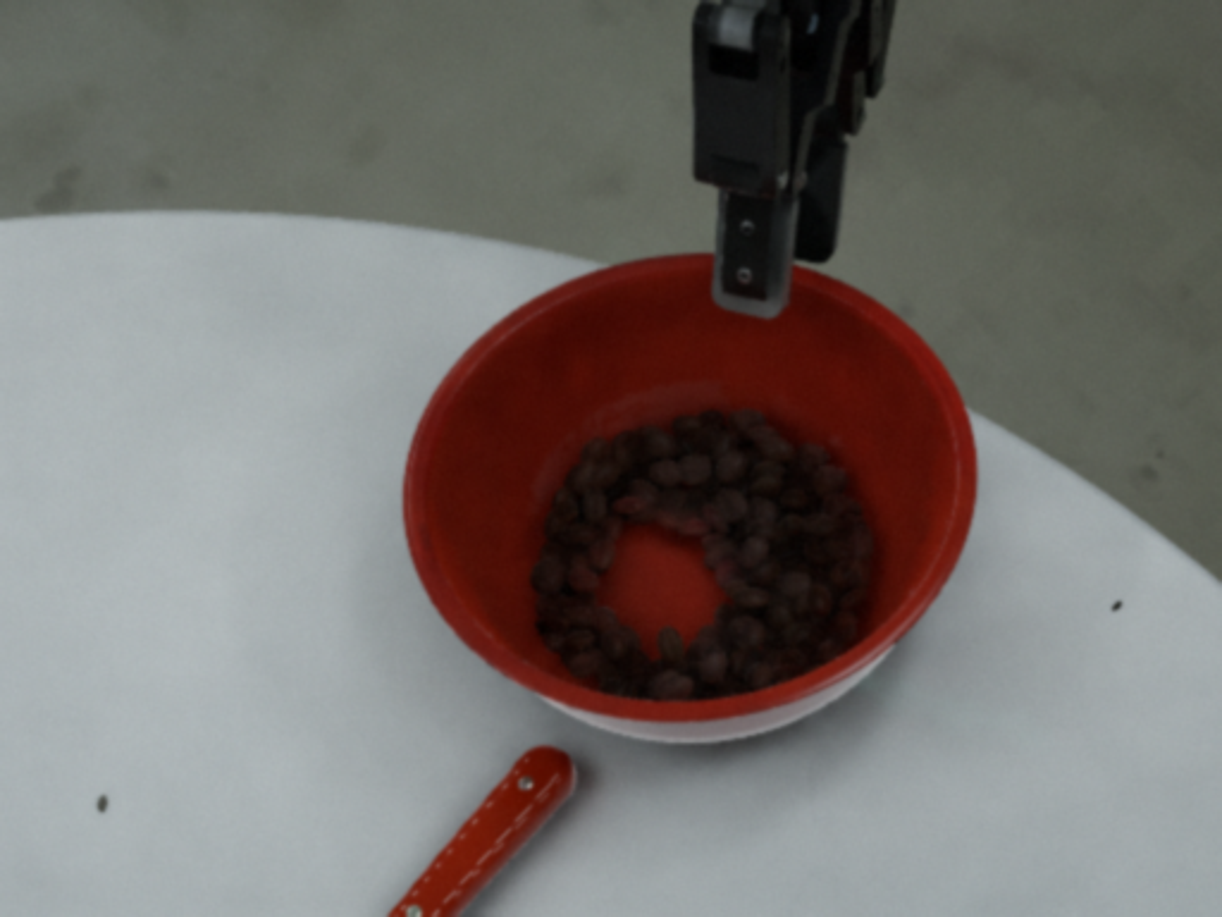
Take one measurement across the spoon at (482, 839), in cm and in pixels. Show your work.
Real size ≈ 1.7 cm
Endpoints: (463, 823), (508, 861)
Size in pixels = √((508 - 463)² + (861 - 823)²) = 59 px
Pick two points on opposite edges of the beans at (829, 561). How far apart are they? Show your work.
Real size ≈ 2.3 cm
Endpoints: (795, 566), (870, 556)
Size in pixels = √((870 - 795)² + (566 - 556)²) = 76 px
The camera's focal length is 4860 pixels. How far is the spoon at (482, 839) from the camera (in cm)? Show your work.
Depth = focal length × real size / size in pixels = 4860 × 1.7 / 59 = 140.0 cm
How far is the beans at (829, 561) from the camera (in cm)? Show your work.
Depth = focal length × real size / size in pixels = 4860 × 2.3 / 76 = 147.1 cm
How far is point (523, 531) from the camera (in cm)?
142.4
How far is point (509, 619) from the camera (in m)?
1.400
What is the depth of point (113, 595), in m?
1.440
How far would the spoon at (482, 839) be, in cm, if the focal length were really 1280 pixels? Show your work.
Depth = focal length × real size / size in pixels = 1280 × 1.7 / 59 = 36.9 cm
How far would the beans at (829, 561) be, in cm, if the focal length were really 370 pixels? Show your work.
Depth = focal length × real size / size in pixels = 370 × 2.3 / 76 = 11.2 cm
